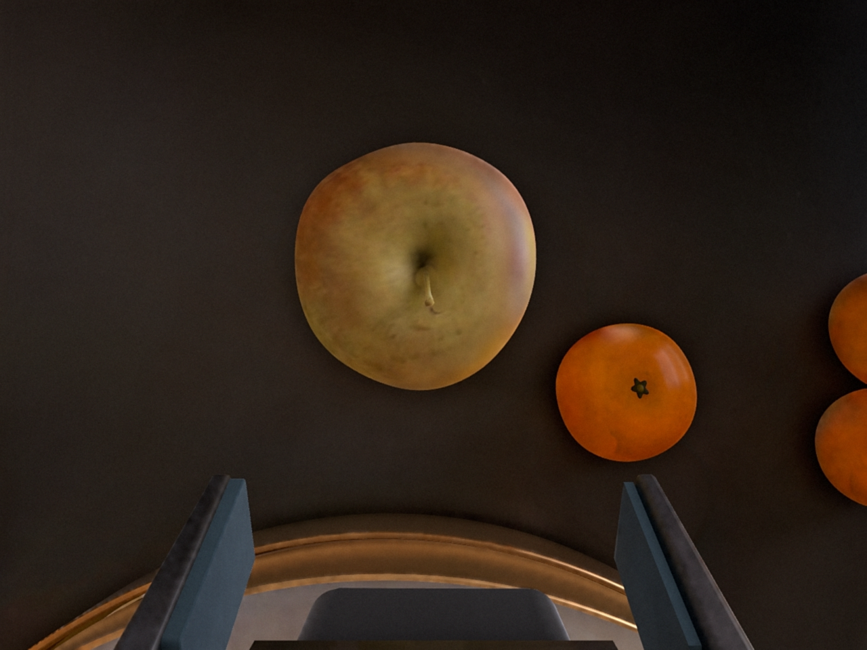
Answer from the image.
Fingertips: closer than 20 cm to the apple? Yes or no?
Yes
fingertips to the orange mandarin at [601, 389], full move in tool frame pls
Right by 5.4 cm; down by 1.3 cm; forward by 8.0 cm
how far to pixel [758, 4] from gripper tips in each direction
Right by 12.7 cm; up by 10.1 cm; forward by 18.4 cm
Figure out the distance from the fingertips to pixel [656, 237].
Approx. 16.2 cm
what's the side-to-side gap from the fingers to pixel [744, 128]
Right by 11.9 cm
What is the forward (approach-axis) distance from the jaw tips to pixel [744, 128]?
Approx. 16.0 cm
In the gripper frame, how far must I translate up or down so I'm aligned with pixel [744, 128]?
Up by 5.7 cm
